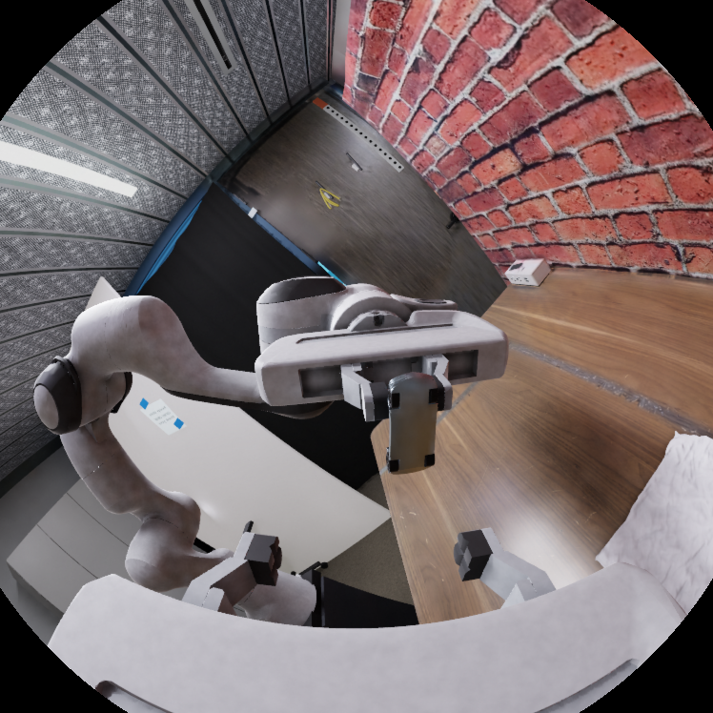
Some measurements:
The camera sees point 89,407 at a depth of 30.3 cm.
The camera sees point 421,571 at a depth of 39.3 cm.
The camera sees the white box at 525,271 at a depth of 70.0 cm.
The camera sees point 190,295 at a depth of 168.5 cm.
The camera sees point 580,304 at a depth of 50.3 cm.
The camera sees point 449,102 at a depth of 44.7 cm.
